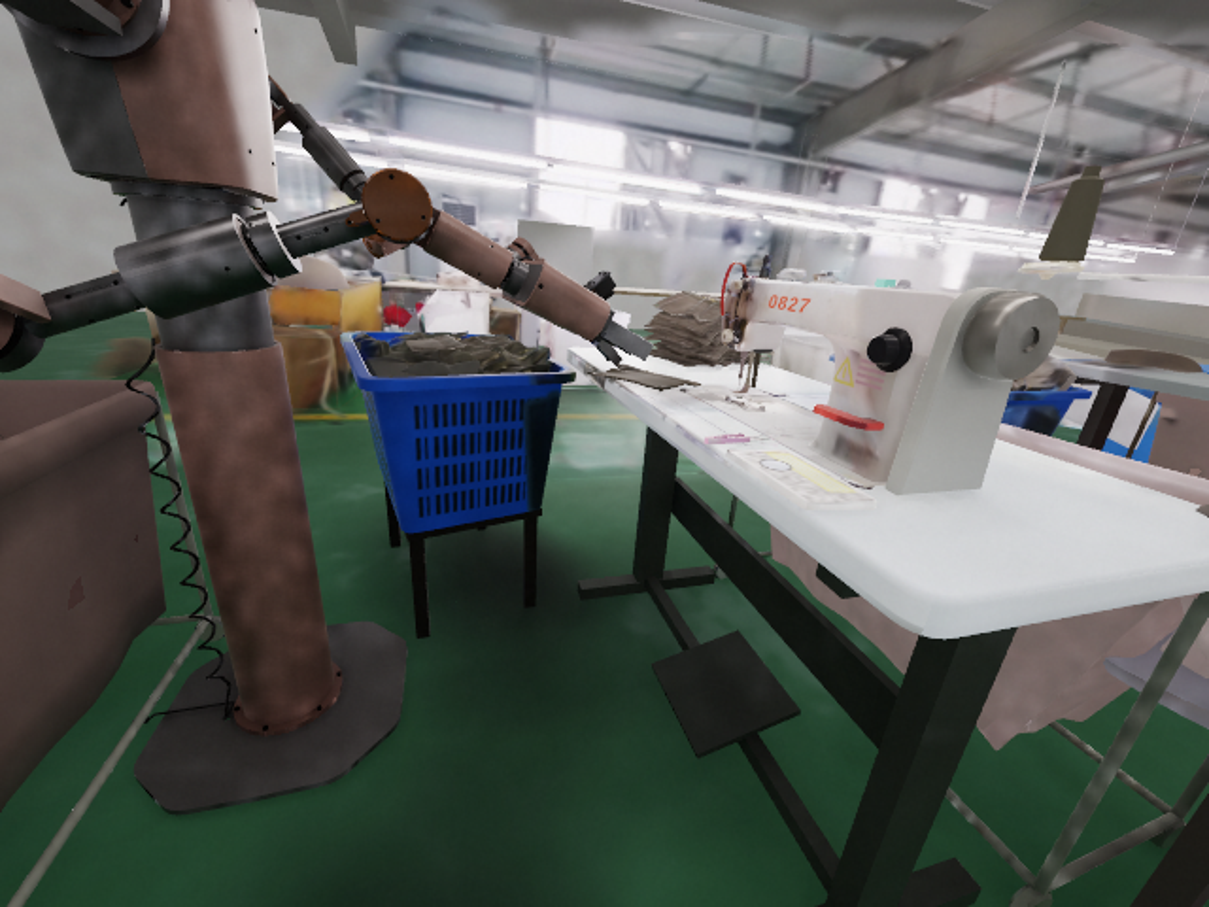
The distance of the blue basket seen at x=437, y=477 from the brown fabric panel seen at x=630, y=373 is about 52 cm.
Width-wise, the sewing machine handwheel comes in at 9 cm.
In terms of distance to the camera, between the white sewing machine seen at x=936, y=420 and the blue basket seen at x=437, y=477 the larger belongs to the blue basket.
The depth of the brown fabric panel seen at x=630, y=373 is 110 cm.
